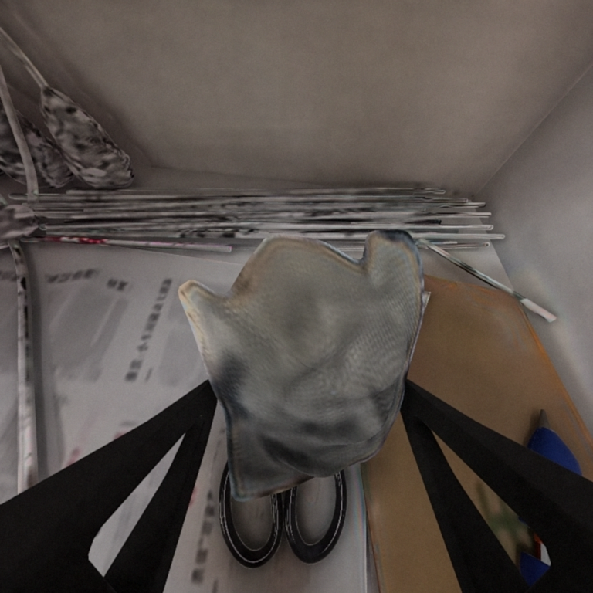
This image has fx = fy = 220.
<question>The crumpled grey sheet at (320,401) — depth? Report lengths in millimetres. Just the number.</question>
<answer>81</answer>
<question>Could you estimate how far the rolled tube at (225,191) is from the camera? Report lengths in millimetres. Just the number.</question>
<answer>287</answer>
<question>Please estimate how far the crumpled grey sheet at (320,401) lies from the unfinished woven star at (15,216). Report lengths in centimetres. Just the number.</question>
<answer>37.7</answer>
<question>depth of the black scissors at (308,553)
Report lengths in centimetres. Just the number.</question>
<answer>14.3</answer>
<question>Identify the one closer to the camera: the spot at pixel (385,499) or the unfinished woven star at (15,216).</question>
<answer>spot at pixel (385,499)</answer>
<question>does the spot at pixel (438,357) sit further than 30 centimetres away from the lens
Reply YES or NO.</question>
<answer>NO</answer>
